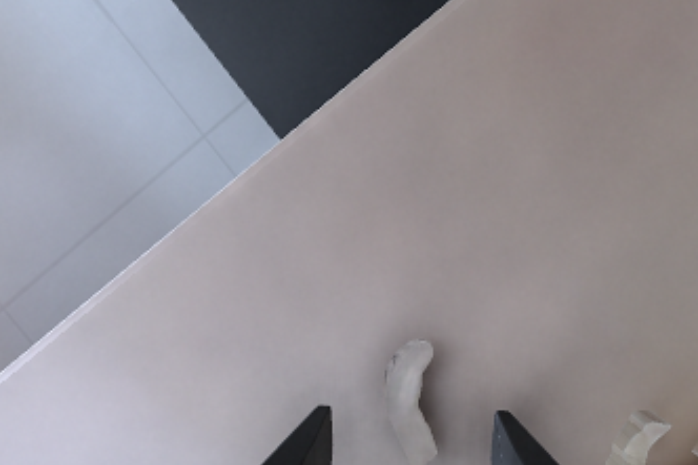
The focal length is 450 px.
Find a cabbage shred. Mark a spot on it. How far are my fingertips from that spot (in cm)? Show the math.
Where the fingertips would meet: at (412, 430), depth ≈ 10.3 cm
Cabbage shred: at (413, 421), depth ≈ 10.8 cm
Ahead = object depth − fingertip depth = 10.8 − 10.3 = 0.5 cm
Right of the fingertips ≈ 0.0 cm
Down from the fingertips ≈ 0.0 cm
Total distance = √(ahead² + right² + down²) = √(0.5² + 0.0² + 0.0²) = 0.5 cm
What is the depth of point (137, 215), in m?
0.944
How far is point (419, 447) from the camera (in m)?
0.108
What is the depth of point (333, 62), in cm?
63.1
